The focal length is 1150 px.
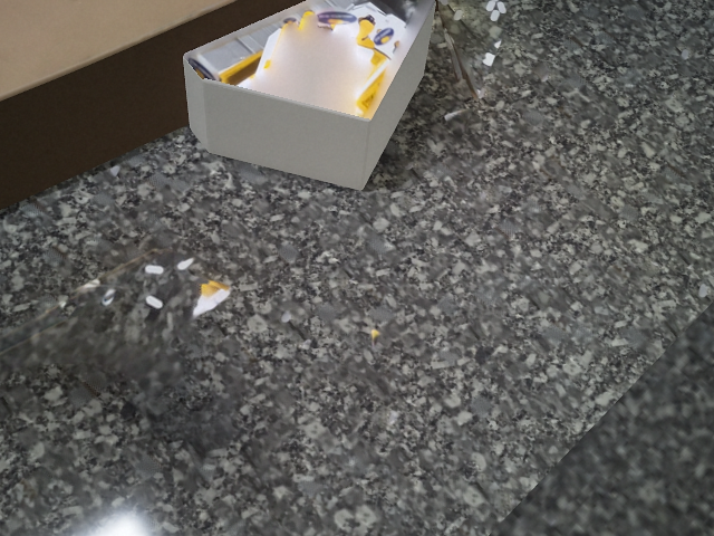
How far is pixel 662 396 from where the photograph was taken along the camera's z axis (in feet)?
4.641

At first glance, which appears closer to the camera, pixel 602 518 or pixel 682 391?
pixel 602 518

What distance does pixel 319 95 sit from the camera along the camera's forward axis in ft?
4.626

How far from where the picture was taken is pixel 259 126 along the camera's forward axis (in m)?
1.460

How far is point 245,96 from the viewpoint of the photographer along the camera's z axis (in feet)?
4.640

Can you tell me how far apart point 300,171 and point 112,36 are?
29.7 centimetres

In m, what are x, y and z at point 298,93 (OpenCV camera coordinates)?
(-0.072, -0.213, 1.409)

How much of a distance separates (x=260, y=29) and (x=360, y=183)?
0.235 metres

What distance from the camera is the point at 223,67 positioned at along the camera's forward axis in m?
1.419

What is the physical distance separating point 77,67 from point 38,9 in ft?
0.341

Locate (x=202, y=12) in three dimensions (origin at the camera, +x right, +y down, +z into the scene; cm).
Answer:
(-19.0, -31.3, 141.8)

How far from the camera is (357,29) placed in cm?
146.5

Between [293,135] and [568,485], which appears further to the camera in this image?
[293,135]

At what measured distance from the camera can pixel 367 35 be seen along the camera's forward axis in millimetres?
1462

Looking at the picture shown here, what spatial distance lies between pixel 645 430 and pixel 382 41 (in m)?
0.582

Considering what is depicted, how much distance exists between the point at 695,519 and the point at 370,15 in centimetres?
73.8

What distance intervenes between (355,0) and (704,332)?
0.618 metres

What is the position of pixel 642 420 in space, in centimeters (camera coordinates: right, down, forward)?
(34.7, 18.5, 139.7)

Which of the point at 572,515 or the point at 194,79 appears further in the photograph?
the point at 194,79

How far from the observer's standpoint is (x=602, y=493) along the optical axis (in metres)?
1.347

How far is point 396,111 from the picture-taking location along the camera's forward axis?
5.035 feet
